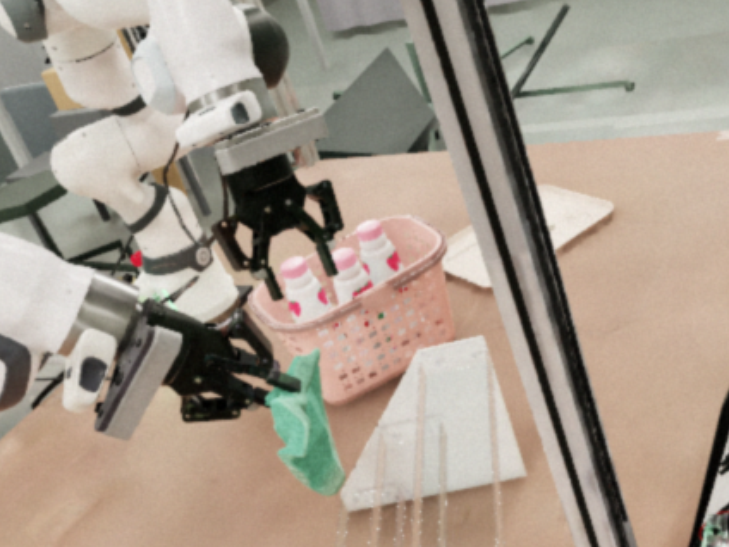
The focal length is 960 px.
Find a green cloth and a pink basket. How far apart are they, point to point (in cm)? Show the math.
Green cloth: at (298, 425), depth ≈ 96.6 cm
Pink basket: at (334, 391), depth ≈ 142.3 cm
Difference in the image plane ≈ 2.6 cm
Depth difference = 142.3 - 96.6 = 45.7 cm
Distance = √(difference in the image plane² + depth difference²) = √(2.6² + 45.7²) = 45.8 cm
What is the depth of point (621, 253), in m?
1.59
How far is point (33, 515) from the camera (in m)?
1.43
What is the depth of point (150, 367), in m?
0.86
